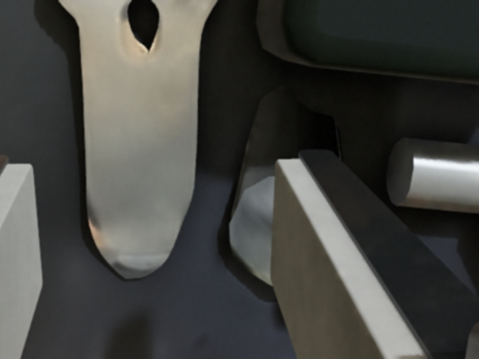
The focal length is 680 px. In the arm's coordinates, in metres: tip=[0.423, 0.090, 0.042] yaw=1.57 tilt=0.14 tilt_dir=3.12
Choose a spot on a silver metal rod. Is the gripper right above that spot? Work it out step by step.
Silver metal rod: pixel (448, 167)
Spot straight below the gripper: (154, 156)
Gap right in the image ≈ 0.056 m
Gap up in the image ≈ -0.001 m
Image right, in the arm's axes = (cos(yaw), sin(yaw)) = (cos(1.57), sin(1.57)) = (0.001, 1.000)
Image up, in the arm's axes = (-sin(yaw), cos(yaw)) = (-1.000, 0.001)
Move = gap right × image right + gap up × image up = 0.056 × (0.001, 1.000) + (-0.001) × (-1.000, 0.001) = (0.001, 0.056) m
New position = tip + move = (0.423, 0.090) + (0.001, 0.056) = (0.424, 0.146) m
Length of the move = √(0.001² + 0.056²) = 0.056 m
Lined up (within 0.02 m)? 0.056 ≥ 0.02, so no
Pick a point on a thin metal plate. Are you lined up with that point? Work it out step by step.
Thin metal plate: pixel (133, 235)
Spot straight below the gripper: (154, 156)
Gap right in the image ≈ -0.005 m
Gap up in the image ≈ -0.016 m
Image right, in the arm's axes = (cos(yaw), sin(yaw)) = (cos(1.57), sin(1.57)) = (0.001, 1.000)
Image up, in the arm's axes = (-sin(yaw), cos(yaw)) = (-1.000, 0.001)
Move = gap right × image right + gap up × image up = -0.005 × (0.001, 1.000) + (-0.016) × (-1.000, 0.001) = (0.016, -0.005) m
New position = tip + move = (0.423, 0.090) + (0.016, -0.005) = (0.439, 0.085) m
Length of the move = √(0.016² + (-0.005)²) = 0.017 m
Lined up (within 0.02 m)? 0.017 < 0.02, so yes
